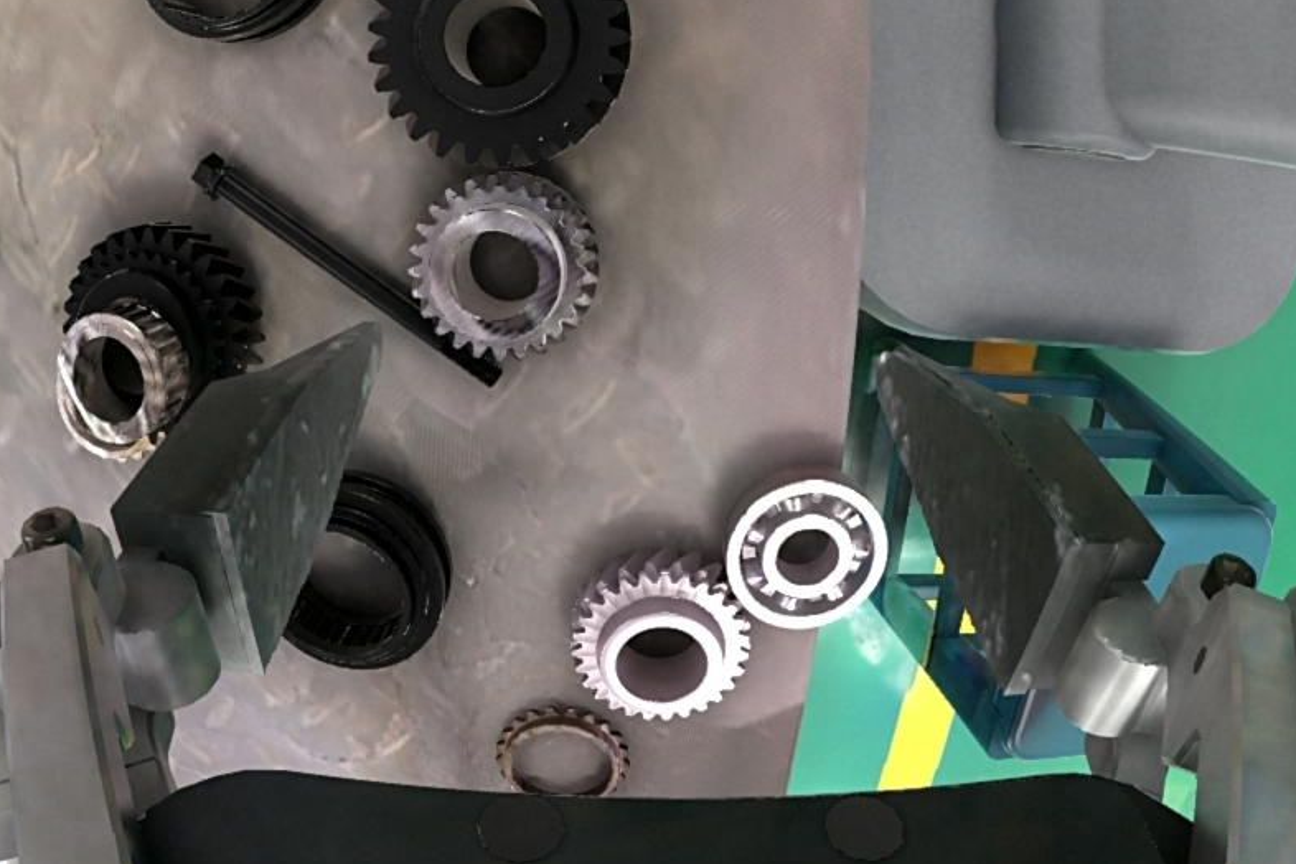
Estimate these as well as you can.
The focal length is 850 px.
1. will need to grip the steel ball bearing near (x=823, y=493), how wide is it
It measures about 0.051 metres.
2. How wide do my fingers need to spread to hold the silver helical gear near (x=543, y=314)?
It measures about 0.054 metres.
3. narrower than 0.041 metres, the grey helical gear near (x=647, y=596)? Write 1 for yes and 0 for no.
0
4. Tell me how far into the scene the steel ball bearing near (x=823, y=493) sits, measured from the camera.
Approximately 0.249 metres.
